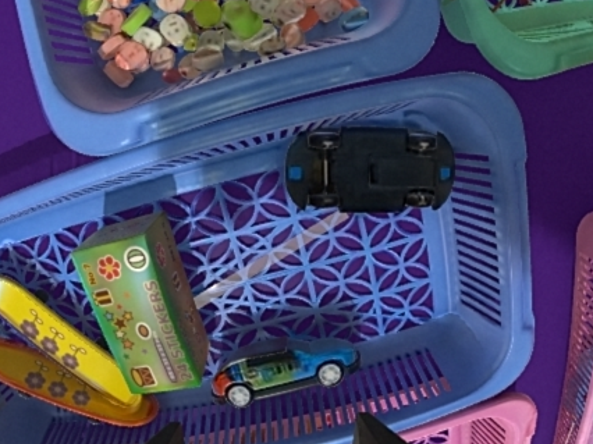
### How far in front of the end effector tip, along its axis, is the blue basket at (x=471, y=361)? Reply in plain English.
Roughly 58 millimetres.

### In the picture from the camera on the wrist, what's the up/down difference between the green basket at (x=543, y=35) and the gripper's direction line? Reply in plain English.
About 118 millimetres up.

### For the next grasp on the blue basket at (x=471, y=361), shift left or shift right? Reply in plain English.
Right!

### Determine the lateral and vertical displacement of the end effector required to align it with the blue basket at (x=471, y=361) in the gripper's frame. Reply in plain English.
Go 90 millimetres right and 21 millimetres down.

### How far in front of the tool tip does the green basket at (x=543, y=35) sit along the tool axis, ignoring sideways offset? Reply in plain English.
Approximately 57 millimetres.

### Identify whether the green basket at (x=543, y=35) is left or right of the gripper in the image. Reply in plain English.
Easy: right.

